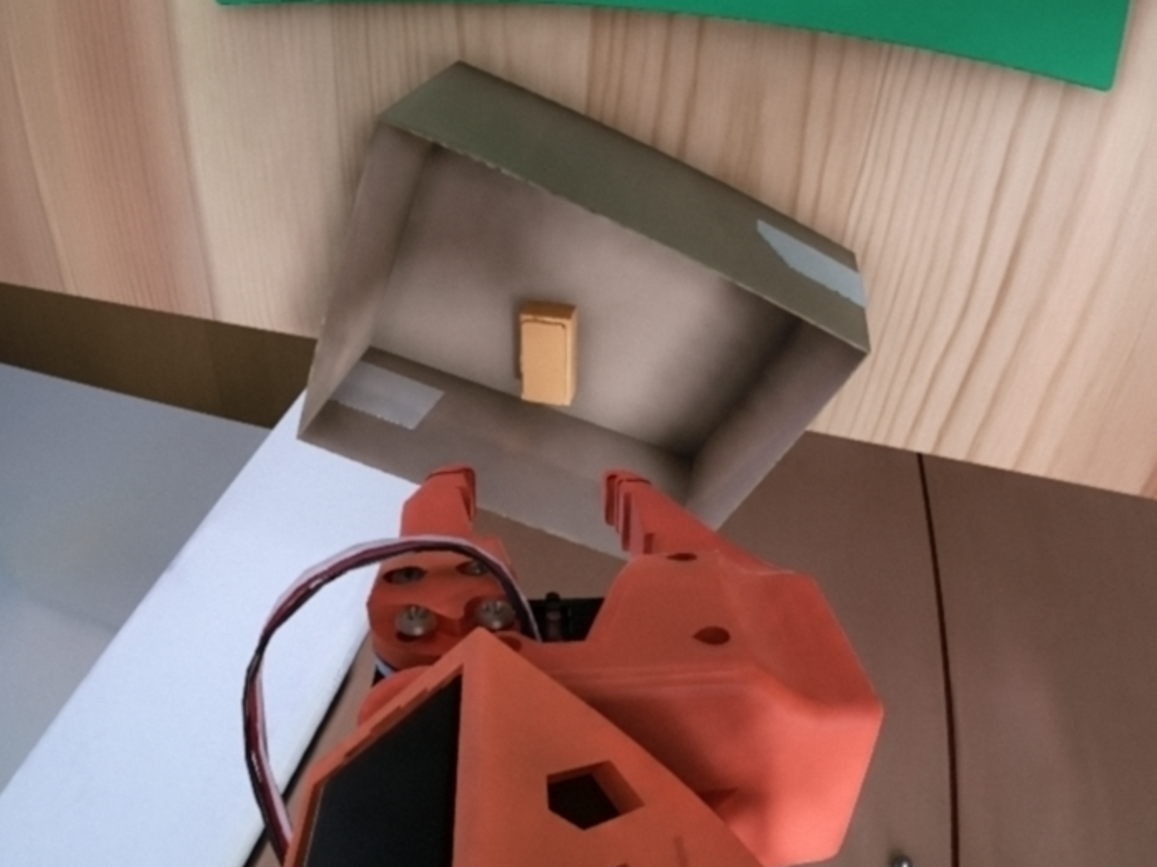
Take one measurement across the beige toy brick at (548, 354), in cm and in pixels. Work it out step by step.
True size ≈ 3.3 cm
Opposite edges: (548, 302), (548, 403)
Apparent size = 403 − 302 = 101 px
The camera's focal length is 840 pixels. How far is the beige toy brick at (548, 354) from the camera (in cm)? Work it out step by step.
Distance = focal length × true size / apparent size = 840 × 3.3 / 101 = 27.4 cm
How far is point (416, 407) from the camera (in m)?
0.270
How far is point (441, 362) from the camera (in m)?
0.287
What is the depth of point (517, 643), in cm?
9.8
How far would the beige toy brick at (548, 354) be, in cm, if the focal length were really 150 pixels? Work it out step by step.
Distance = focal length × true size / apparent size = 150 × 3.3 / 101 = 4.9 cm
